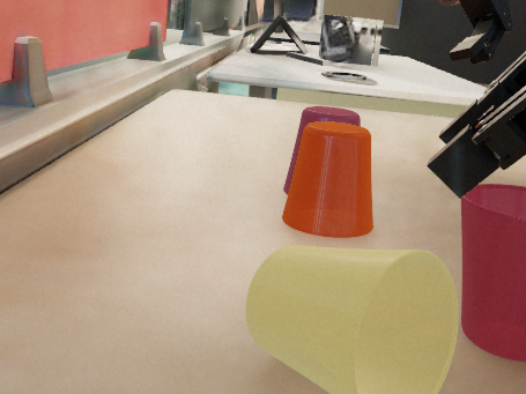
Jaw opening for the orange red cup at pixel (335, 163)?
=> approximately 0.063 meters
